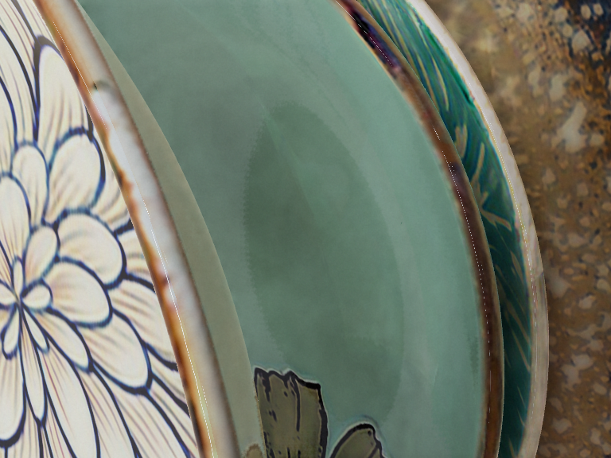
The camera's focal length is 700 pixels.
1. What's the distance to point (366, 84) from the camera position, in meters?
approx. 0.150 meters
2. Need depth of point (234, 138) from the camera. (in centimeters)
approx. 19.6 centimeters
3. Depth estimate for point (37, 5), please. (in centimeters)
approx. 7.2 centimeters
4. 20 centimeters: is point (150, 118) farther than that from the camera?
no
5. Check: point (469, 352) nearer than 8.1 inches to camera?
yes
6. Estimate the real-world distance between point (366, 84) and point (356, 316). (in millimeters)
approx. 59 millimeters
